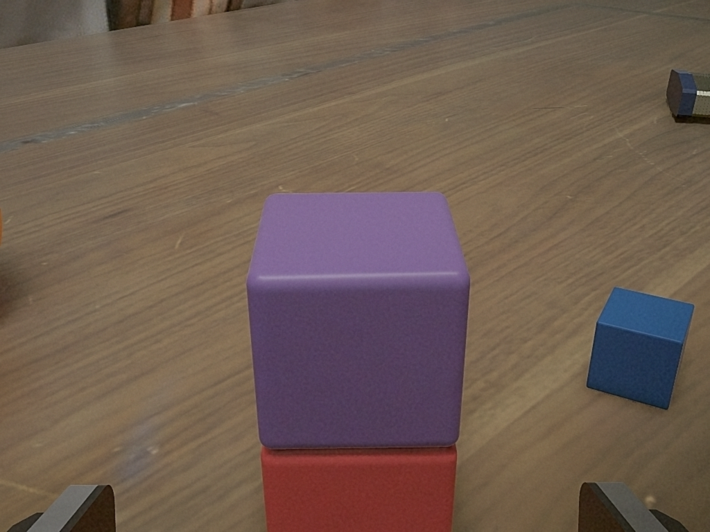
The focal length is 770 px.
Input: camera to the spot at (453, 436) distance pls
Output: 15.7 cm
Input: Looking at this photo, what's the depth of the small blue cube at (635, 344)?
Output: 23.2 cm
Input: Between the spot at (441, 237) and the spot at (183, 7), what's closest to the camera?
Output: the spot at (441, 237)
